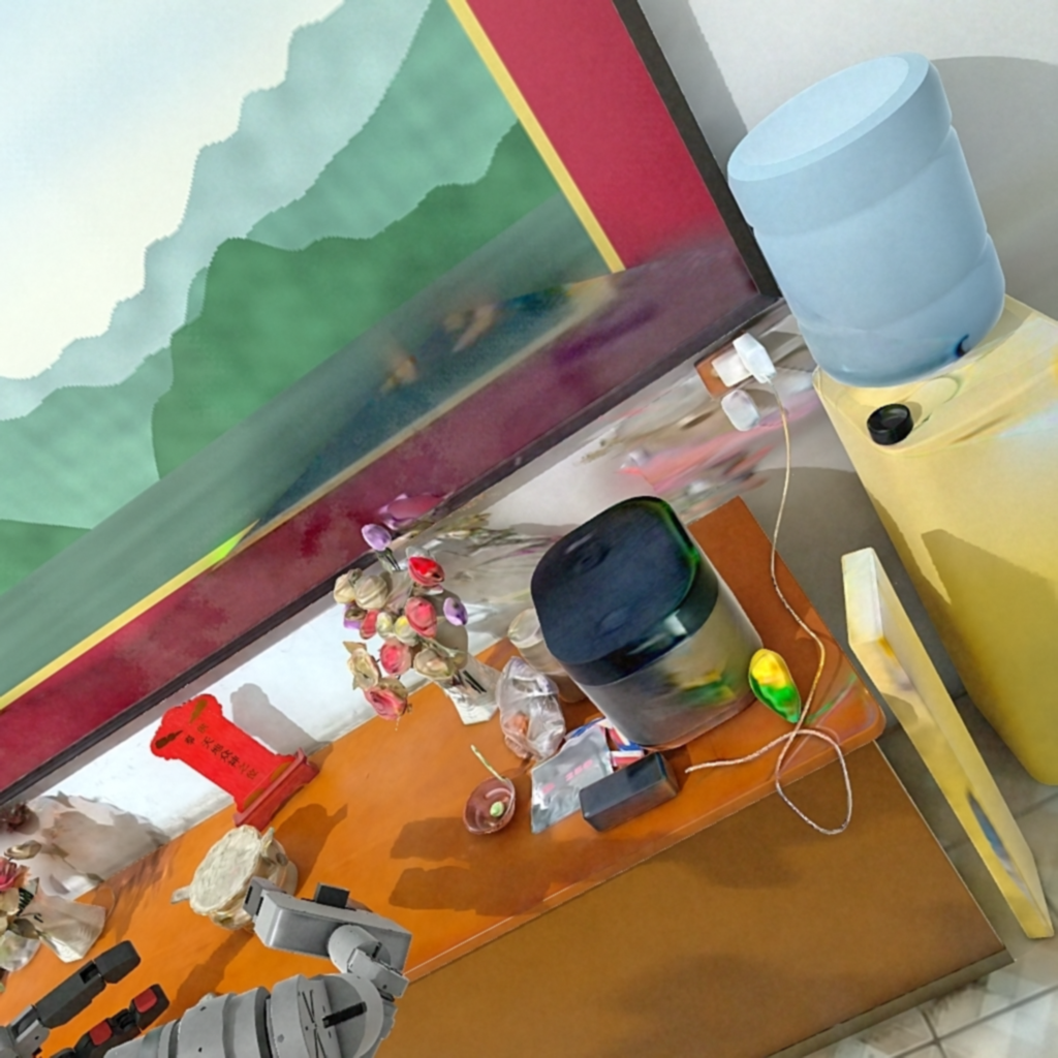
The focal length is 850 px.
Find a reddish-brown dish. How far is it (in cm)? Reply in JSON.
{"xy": [477, 815], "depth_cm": 138.4}
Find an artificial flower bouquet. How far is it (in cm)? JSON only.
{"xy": [432, 631], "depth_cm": 130.2}
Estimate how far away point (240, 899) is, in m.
1.451
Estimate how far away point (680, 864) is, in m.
1.260
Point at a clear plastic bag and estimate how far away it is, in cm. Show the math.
Pixel: (522, 715)
Edge pixels: (520, 658), (539, 761)
Apparent size = sqrt((539 - 520)^2 + (761 - 658)^2) = 105 px
Actual size: about 17.3 cm
Distance = focal length * actual size / apparent size = 850 * 17.3 / 105 = 140.0 cm
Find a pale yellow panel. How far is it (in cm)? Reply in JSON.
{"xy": [866, 605], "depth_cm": 113.1}
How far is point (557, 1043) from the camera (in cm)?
148.9
